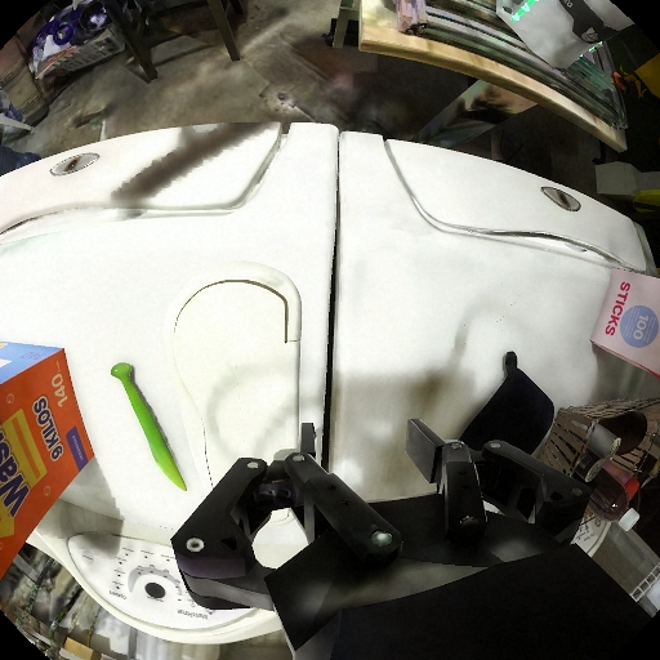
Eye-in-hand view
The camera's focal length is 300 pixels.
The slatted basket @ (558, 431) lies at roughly 330 millimeters from the camera.
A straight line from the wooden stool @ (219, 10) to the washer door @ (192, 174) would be 1025 millimeters long.
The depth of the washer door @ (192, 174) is 252 millimeters.
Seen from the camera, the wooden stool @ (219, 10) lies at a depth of 550 millimeters.
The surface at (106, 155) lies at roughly 249 millimeters from the camera.
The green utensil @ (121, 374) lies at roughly 246 millimeters from the camera.
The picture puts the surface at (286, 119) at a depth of 975 millimeters.
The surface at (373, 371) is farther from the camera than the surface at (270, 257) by 46 millimeters.
